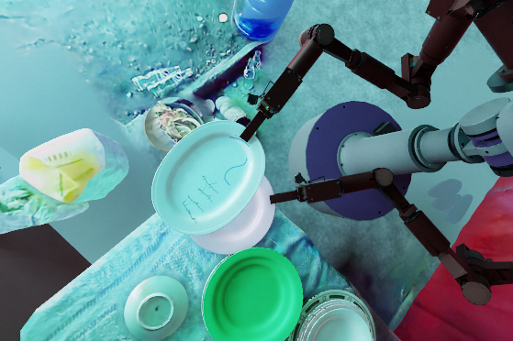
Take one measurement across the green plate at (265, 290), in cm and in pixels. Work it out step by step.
Real size ≈ 23.9 cm
Opposite edges: (203, 299), (302, 299)
Apparent size = 302 − 203 = 99 px
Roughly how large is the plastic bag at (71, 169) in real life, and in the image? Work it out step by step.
Real size ≈ 36.7 cm
Opposite edges: (31, 184), (124, 151)
Apparent size = √((124 − 31)² + (184 − 151)²) = 99 px
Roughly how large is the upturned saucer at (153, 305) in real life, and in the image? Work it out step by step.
Real size ≈ 13.6 cm
Opposite edges: (135, 287), (176, 329)
Apparent size = √((176 − 135)² + (329 − 287)²) = 59 px
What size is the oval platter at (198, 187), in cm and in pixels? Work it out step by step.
Real size ≈ 23.6 cm
Opposite edges: (164, 222), (245, 141)
Apparent size = √((245 − 164)² + (222 − 141)²) = 115 px
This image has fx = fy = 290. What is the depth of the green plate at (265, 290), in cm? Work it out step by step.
Distance from the camera = focal length × real size ÷ apparent size = 290 × 23.9 ÷ 99 = 70.0 cm
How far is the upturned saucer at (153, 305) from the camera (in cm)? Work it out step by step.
Distance from the camera = focal length × real size ÷ apparent size = 290 × 13.6 ÷ 59 = 66.8 cm
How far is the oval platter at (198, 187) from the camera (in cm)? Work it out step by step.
Distance from the camera = focal length × real size ÷ apparent size = 290 × 23.6 ÷ 115 = 59.5 cm
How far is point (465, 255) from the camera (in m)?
0.822
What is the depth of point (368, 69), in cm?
75.3
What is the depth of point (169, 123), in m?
1.389
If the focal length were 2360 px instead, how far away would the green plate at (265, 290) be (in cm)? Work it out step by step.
Distance from the camera = focal length × real size ÷ apparent size = 2360 × 23.9 ÷ 99 = 569.7 cm
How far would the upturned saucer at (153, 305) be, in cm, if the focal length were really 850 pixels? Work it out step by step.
Distance from the camera = focal length × real size ÷ apparent size = 850 × 13.6 ÷ 59 = 195.9 cm
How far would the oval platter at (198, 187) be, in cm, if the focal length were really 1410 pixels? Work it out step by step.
Distance from the camera = focal length × real size ÷ apparent size = 1410 × 23.6 ÷ 115 = 289.4 cm
